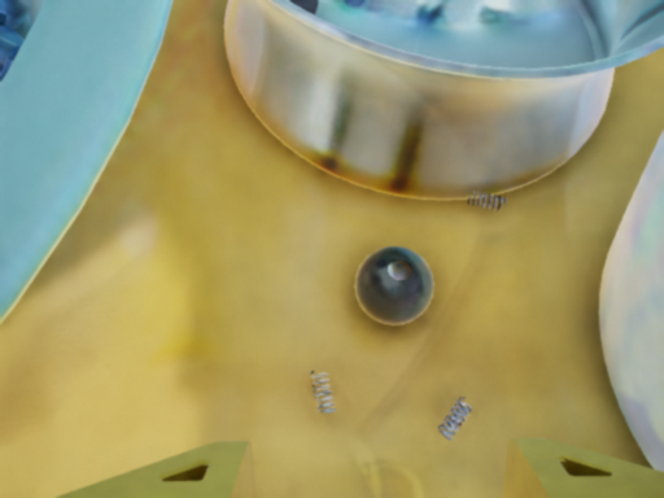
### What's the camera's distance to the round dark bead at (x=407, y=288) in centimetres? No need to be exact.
16

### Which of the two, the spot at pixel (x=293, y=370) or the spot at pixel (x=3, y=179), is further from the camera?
spot at pixel (x=293, y=370)

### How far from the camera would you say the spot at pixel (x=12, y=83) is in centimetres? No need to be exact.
9

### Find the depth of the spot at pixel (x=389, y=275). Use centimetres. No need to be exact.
16

